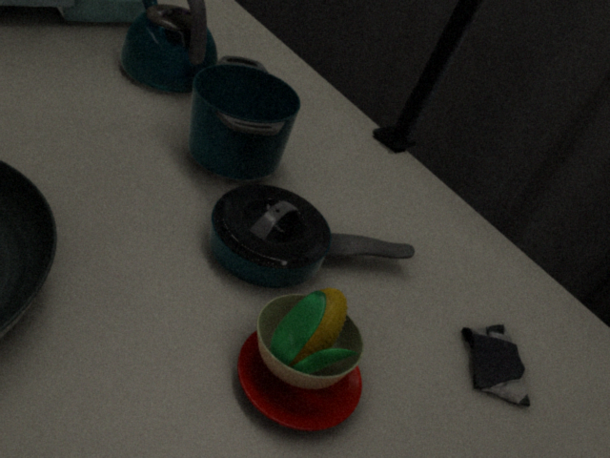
The distance from the camera to the point at (273, 28) comes out to 168.7 centimetres.
Of the teal frying pan at pixel (257, 274) and the toy food at pixel (298, 332), the one nearer the lens is the toy food.
Checking the point at (541, 103) against the teal pot at pixel (253, 135), the farther from the camera turns out to be the point at (541, 103).
The point at (437, 425) appears at a camera distance of 42.6 centimetres.
As the crow flies, the teal frying pan at pixel (257, 274) to the point at (437, 425) is 18.9 centimetres.
